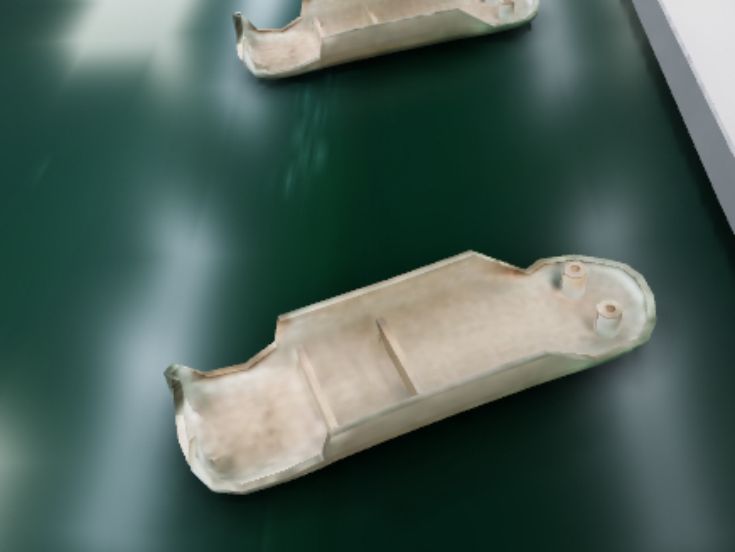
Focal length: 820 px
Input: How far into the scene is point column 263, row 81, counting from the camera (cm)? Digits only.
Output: 24.4
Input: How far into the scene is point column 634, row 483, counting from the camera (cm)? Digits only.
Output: 14.0
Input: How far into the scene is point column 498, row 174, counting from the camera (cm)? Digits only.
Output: 20.3
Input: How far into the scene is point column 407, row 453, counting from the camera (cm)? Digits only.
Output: 14.7
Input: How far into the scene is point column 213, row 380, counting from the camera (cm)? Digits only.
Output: 15.6
